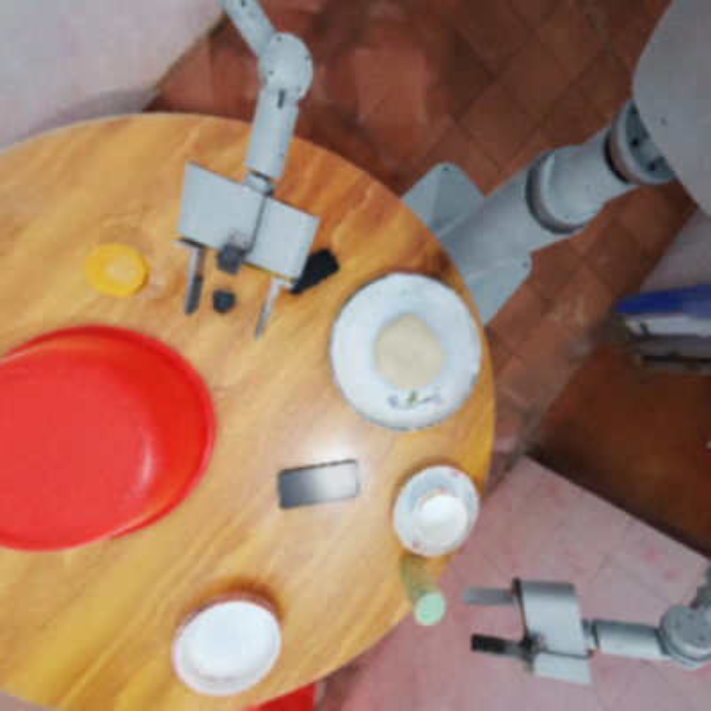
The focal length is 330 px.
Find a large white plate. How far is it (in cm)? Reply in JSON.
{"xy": [352, 333], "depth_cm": 69.7}
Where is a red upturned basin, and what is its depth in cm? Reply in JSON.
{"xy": [119, 466], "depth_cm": 50.4}
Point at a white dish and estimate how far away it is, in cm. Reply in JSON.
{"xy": [235, 656], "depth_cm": 66.0}
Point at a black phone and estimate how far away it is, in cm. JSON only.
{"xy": [288, 491], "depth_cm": 68.0}
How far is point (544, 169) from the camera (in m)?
0.572
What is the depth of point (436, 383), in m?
0.744
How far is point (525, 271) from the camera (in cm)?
117.7
